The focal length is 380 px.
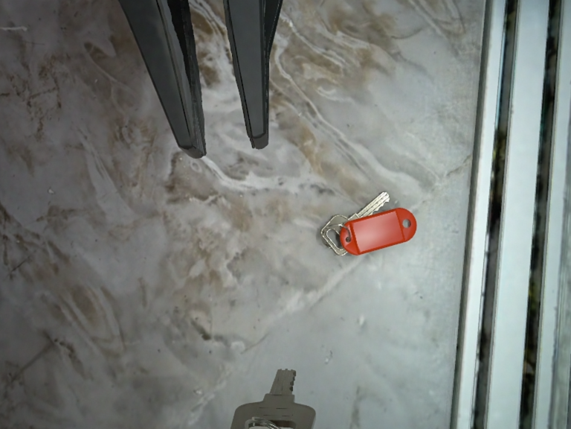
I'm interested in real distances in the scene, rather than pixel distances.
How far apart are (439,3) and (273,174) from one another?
161 mm

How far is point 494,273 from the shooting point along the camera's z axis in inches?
9.82

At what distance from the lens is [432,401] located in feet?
0.770

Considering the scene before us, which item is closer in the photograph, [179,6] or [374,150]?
[179,6]

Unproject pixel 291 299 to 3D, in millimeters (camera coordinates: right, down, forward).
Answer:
(4, 53, 238)

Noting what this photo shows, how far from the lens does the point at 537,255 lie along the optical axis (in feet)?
0.829

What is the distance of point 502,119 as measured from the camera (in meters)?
0.260

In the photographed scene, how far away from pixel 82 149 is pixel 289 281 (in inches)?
6.16

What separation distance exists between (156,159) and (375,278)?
0.158 meters

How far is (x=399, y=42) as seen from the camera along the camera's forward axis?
25.3cm

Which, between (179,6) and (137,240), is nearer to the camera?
(179,6)

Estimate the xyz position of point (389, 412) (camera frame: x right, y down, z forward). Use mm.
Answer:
(64, 122, 234)

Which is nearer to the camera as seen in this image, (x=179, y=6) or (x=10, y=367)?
(x=179, y=6)

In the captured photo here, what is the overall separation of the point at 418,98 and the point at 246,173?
0.405 ft

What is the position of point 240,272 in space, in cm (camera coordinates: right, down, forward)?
(-2.8, 3.7, 23.9)

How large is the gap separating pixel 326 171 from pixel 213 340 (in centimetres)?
12.7

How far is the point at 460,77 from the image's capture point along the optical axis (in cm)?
25.2

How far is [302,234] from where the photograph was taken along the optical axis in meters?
0.241

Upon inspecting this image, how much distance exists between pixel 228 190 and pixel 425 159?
129mm

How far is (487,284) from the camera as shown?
251 millimetres

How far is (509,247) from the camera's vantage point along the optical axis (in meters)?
0.245
